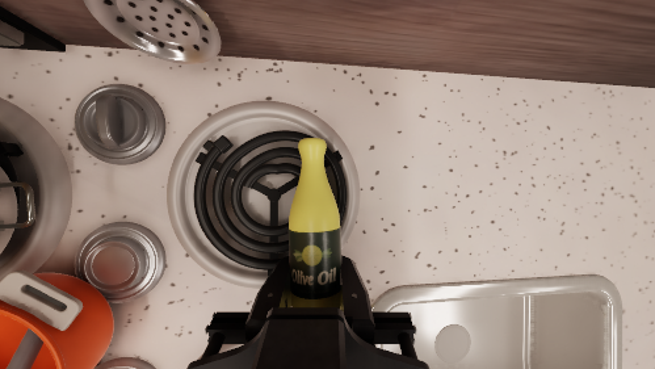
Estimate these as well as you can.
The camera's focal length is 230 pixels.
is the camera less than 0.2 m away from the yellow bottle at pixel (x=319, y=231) Yep
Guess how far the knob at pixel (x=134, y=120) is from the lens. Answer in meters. 0.157 m
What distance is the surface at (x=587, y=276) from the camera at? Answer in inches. 8.2 in
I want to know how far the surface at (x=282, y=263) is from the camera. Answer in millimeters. 145 mm
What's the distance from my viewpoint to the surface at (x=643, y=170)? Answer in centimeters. 21.8 cm
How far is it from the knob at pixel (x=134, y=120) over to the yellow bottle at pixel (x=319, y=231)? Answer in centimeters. 14.5 cm
